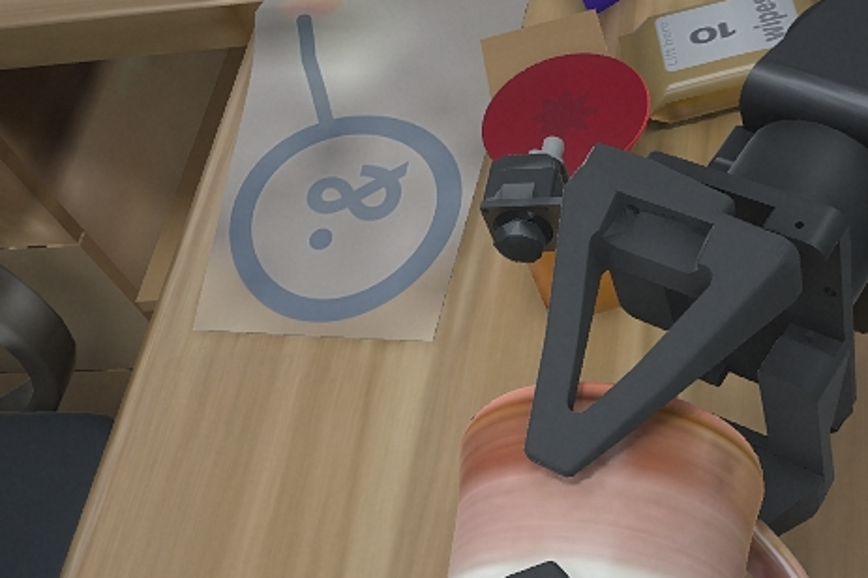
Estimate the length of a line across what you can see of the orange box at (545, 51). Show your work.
Real size ≈ 6.7 cm
Endpoints: (485, 69), (601, 35)
Apparent size = sqrt((601 - 485)^2 + (69 - 35)^2) = 121 px
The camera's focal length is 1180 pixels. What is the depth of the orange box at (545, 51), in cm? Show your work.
Depth = focal length * real size / apparent size = 1180 * 6.7 / 121 = 65.3 cm
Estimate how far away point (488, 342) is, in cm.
65.8
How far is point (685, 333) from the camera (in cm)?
29.3
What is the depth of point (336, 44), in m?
0.81
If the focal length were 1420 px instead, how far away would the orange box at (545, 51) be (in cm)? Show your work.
Depth = focal length * real size / apparent size = 1420 * 6.7 / 121 = 78.6 cm
